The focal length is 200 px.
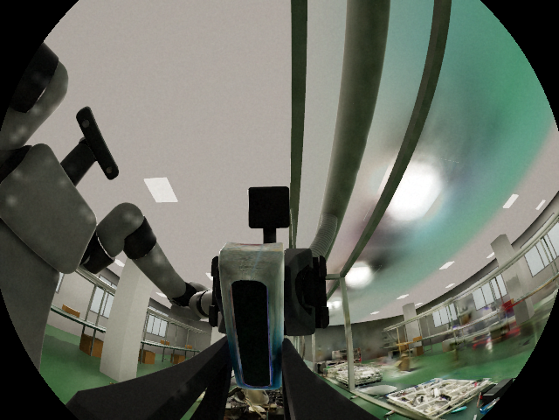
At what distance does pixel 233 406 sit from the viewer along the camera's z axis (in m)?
0.543

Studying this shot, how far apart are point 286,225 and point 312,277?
66 mm

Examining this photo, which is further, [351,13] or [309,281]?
[351,13]

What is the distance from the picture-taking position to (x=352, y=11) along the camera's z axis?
0.351 metres

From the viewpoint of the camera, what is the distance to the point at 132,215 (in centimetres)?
32.4

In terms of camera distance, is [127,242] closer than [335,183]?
Yes

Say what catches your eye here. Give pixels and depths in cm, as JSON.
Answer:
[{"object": "trays", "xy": [369, 367], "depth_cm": 111.3}, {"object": "plastic case", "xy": [250, 256], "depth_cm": 7.0}]

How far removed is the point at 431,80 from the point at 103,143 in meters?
0.910

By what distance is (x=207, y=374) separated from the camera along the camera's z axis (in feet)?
0.156

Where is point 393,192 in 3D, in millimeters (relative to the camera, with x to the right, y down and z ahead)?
(521, -78, 811)

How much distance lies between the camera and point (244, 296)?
0.067 meters

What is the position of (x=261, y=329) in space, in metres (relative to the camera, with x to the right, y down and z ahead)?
(-0.007, 0.047, 0.068)

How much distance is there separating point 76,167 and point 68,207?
95 mm

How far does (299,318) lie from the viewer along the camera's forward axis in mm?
97

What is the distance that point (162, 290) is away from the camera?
41.3 centimetres

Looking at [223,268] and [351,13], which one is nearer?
[223,268]

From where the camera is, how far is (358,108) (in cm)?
57.5

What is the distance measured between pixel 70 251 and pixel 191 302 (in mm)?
302
